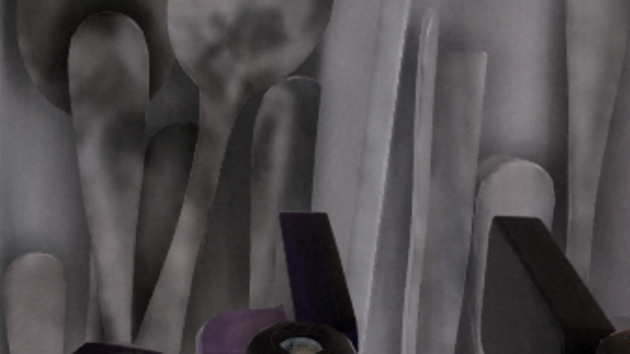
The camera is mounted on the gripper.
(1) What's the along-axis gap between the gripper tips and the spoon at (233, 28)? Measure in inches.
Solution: Approx. 4.1 in
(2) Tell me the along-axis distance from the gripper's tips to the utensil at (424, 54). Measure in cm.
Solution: Approx. 8.6 cm
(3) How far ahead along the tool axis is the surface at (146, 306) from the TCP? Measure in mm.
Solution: Approx. 101 mm
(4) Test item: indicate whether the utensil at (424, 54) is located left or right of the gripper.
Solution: Right
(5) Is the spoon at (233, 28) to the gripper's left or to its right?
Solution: Left
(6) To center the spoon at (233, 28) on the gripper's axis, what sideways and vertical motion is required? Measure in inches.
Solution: 0.9 in left / 0.5 in up
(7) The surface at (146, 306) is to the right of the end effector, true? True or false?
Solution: False
